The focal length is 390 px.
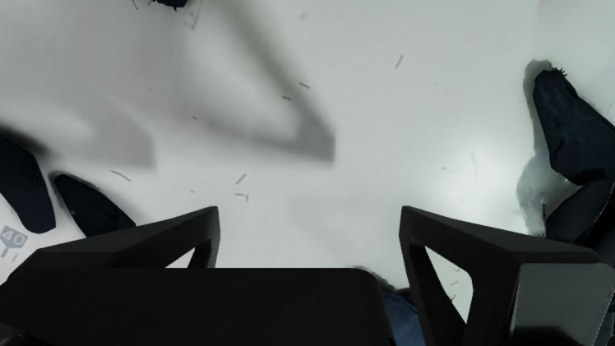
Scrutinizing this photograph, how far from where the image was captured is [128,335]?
0.207 ft

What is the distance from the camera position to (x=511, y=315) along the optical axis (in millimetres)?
79

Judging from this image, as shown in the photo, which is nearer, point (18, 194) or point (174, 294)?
point (174, 294)

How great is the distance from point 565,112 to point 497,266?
0.11m

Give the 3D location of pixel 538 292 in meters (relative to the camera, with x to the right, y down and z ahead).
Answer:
(0.045, 0.024, 0.077)

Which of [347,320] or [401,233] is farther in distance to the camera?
[401,233]

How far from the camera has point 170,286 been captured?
7.0 centimetres

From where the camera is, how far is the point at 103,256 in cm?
7.6

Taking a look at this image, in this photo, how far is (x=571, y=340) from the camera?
0.08 meters

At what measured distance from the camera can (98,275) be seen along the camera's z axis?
71 mm

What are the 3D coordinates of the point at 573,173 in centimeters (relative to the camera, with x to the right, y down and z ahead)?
(11.5, 0.0, 17.0)

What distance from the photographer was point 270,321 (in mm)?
63

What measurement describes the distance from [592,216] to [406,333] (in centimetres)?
10.4

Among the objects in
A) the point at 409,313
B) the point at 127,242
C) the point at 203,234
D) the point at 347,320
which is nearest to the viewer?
the point at 347,320

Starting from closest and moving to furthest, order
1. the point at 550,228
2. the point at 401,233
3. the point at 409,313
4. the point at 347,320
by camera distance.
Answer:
1. the point at 347,320
2. the point at 401,233
3. the point at 550,228
4. the point at 409,313

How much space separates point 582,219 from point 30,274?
202 mm

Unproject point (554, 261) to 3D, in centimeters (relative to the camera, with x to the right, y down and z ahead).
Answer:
(4.7, 1.7, 7.5)

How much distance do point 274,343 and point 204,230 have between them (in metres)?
0.08

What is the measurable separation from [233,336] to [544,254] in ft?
0.20

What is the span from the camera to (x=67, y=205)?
173mm

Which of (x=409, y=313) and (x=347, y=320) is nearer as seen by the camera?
(x=347, y=320)

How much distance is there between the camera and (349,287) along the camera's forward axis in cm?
6.8
